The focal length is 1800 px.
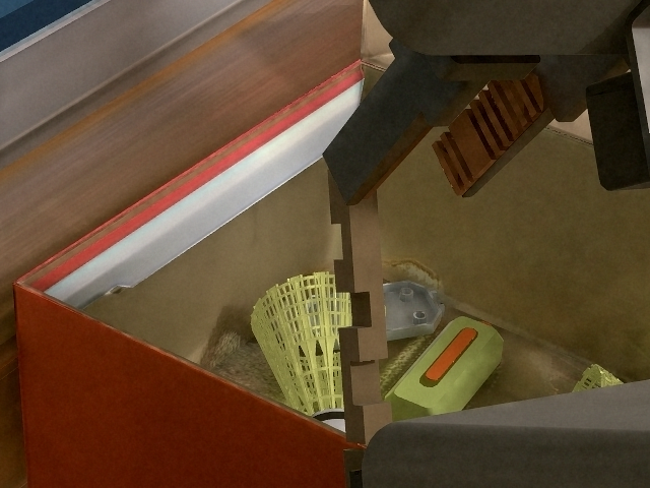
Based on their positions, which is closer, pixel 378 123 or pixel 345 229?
pixel 378 123

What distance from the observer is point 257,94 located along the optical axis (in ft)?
2.77

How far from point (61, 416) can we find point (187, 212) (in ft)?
0.33

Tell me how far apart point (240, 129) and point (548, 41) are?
0.45 meters

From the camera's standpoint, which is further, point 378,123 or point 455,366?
point 455,366

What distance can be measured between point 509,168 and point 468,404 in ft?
0.35

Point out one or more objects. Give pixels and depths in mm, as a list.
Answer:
- yellow shuttlecock (344, 317): 778 mm
- notched wooden stick (361, 260): 472 mm

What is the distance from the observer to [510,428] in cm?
35.1

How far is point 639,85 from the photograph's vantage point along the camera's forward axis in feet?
1.24

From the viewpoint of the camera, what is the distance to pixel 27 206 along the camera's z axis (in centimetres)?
76.2

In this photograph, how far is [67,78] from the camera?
799mm

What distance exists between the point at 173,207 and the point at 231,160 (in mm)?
39

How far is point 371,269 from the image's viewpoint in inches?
18.65

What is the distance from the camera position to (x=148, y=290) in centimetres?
75.3

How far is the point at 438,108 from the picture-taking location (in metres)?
0.41

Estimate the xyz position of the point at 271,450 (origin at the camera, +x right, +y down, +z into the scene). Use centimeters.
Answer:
(-1.9, 7.4, 64.2)

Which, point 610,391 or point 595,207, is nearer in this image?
point 610,391

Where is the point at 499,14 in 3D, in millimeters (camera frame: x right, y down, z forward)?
(34, -45, 357)
